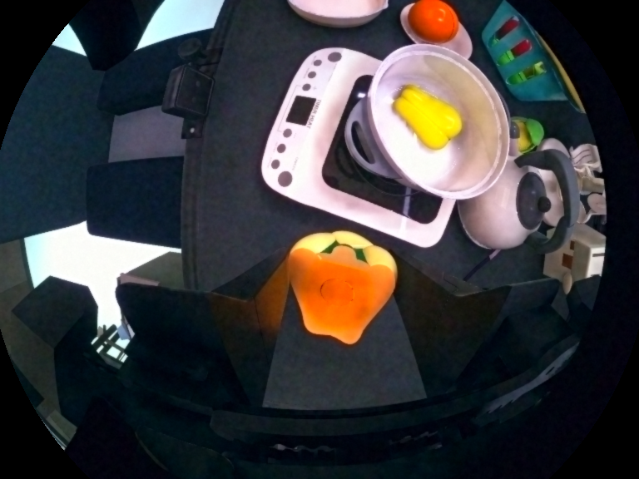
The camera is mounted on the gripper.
Input: Find how much the yellow vegetable at 423,107 is above or below the end effector axis, per the wrist camera. [m] Format: JSON Count up as positive.
Output: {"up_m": 0.090}
Input: How far should the end effector advance along its axis to be level with the yellow vegetable at 423,107 in m? Format: JSON
Output: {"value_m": 0.081}
Input: How far do you have to raise or lower the gripper, in its own frame, to point straight at the kettle lid at 529,209 in m? Format: JSON Positive means up.
Output: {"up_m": 0.020}
Input: You're looking through the wrist camera. How would you move to aim straight at the white pot at 473,172 in m? Format: JSON Positive means left and up.
Output: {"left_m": -0.121, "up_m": 0.042}
Input: Does the kettle lid at 529,209 appear on the left or right relative to the tool tip? Format: JSON
Output: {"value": "right"}
Input: On the wrist camera, does the arm need to shift up or down to be pointed dead at the toy orange at 432,27? Format: JSON
Output: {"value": "up"}
